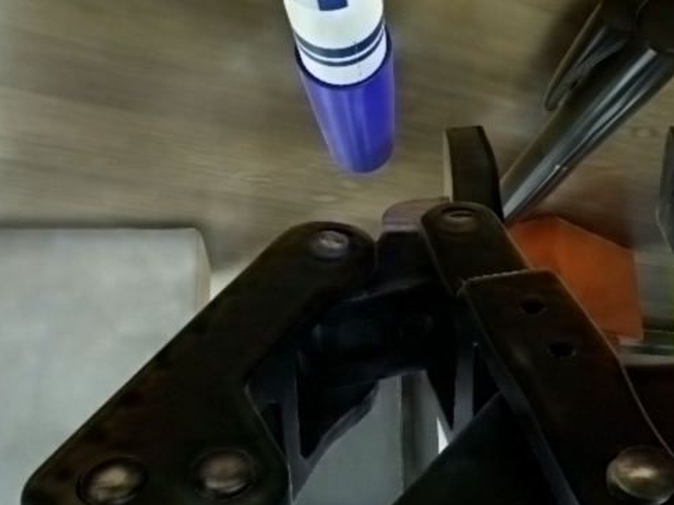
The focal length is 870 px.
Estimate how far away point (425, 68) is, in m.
0.168
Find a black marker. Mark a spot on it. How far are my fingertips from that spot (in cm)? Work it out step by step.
Where the fingertips would meet: pixel (568, 170), depth: about 17.4 cm
Black marker: pixel (515, 193), depth: about 21.5 cm
Forward = object depth - fingertip depth = 21.5 - 17.4 = 4.1 cm
Right of the fingertips: about -0.7 cm
Down from the fingertips: about 0.5 cm
Straight-line distance = sqrt(forward^2 + right^2 + down^2) = sqrt(4.1^2 + (-0.7)^2 + 0.5^2) = 4.2 cm
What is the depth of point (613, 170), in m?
0.231
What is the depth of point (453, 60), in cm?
16.6
